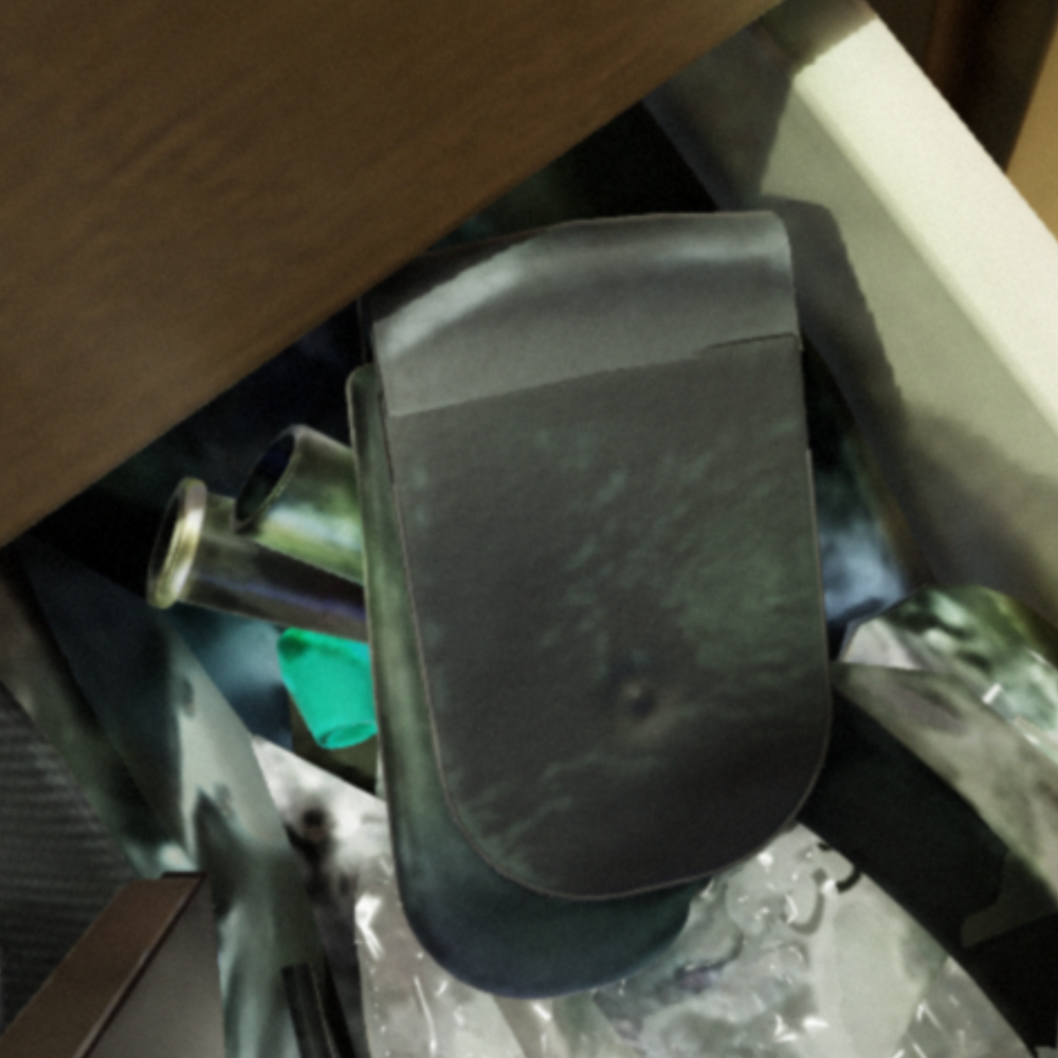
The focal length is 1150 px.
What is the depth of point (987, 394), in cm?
13.4
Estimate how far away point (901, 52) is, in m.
0.13
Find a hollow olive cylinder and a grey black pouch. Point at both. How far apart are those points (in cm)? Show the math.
Hollow olive cylinder: pixel (306, 504), depth ≈ 13.2 cm
Grey black pouch: pixel (634, 400), depth ≈ 13.2 cm
Offset in the image plane ≈ 4.0 cm
Depth offset = 13.2 − 13.2 = 0.0 cm
Distance = √(offset in the image plane² + depth offset²) = √(4.0² + 0.0²) = 4.0 cm
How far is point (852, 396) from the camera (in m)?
0.19
